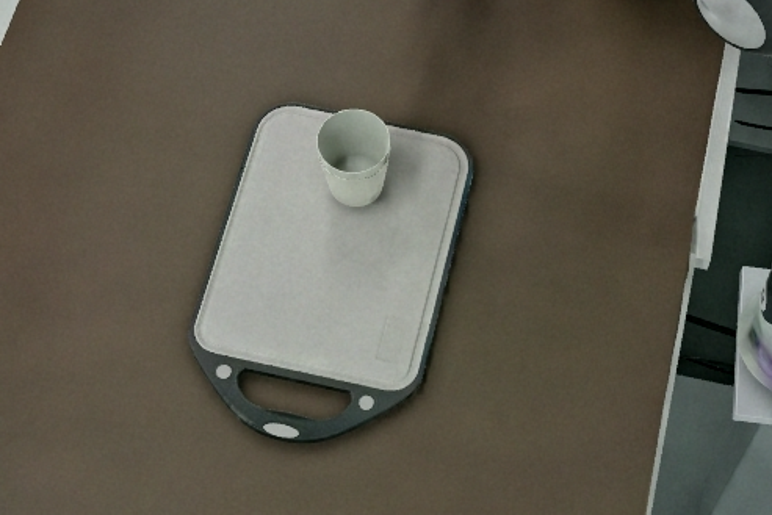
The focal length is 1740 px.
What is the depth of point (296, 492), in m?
1.739
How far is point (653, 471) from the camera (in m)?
1.765
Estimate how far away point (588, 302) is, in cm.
184.3
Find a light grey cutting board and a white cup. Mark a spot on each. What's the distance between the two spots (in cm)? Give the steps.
Light grey cutting board: at (299, 246), depth ≈ 184.6 cm
White cup: at (342, 191), depth ≈ 182.8 cm
Offset in the image plane ≈ 7.4 cm
Depth offset = 184.6 − 182.8 = 1.8 cm
Distance = √(offset in the image plane² + depth offset²) = √(7.4² + 1.8²) = 7.6 cm
